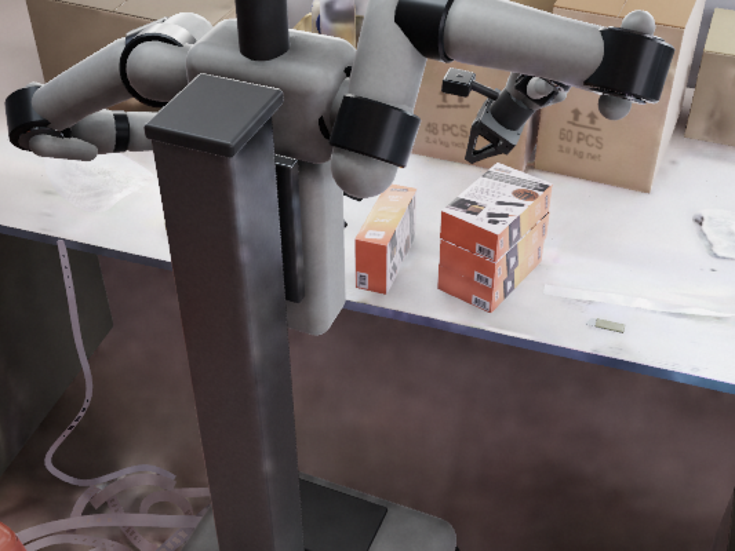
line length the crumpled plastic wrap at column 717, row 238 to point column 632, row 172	0.20 metres.
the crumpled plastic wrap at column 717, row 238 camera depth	1.76 metres.
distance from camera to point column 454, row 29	1.12 metres.
